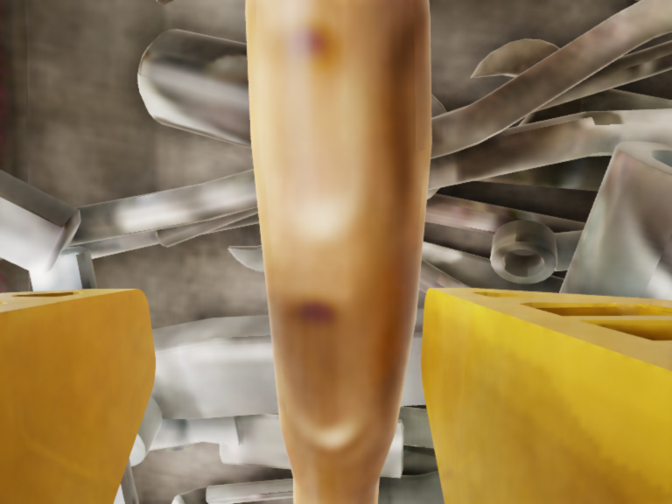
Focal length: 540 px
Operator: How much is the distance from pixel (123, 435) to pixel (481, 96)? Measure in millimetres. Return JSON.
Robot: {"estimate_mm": 93}
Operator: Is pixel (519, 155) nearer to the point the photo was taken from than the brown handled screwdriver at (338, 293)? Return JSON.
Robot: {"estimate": false}
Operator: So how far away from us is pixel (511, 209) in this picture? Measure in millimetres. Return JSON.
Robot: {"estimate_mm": 116}
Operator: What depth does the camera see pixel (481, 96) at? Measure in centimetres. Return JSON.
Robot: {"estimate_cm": 11.4}
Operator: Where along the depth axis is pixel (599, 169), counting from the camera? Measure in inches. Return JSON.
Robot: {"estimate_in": 4.3}
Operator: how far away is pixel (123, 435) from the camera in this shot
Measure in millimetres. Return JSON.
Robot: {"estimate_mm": 67}
